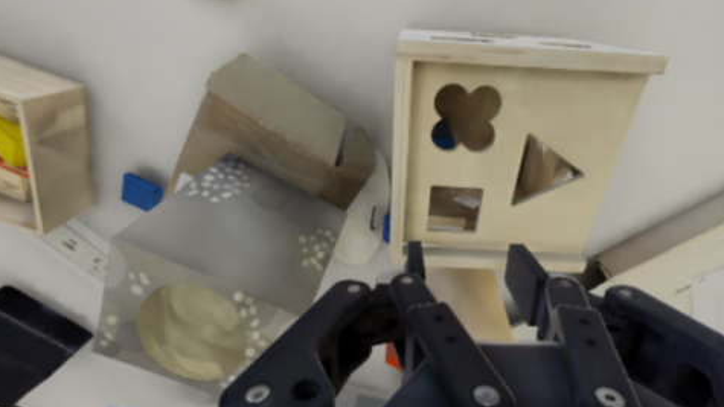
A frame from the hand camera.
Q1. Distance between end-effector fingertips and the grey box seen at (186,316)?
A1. 170 millimeters

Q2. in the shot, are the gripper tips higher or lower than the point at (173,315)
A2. higher

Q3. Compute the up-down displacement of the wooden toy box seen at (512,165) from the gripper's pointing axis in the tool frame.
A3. 34 millimeters up

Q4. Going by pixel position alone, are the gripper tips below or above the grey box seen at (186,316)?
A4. above

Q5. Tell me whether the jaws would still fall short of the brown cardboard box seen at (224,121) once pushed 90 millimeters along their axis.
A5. yes

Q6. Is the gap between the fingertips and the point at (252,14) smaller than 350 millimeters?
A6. yes

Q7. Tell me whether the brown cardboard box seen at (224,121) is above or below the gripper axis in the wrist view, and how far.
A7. 55 millimeters up

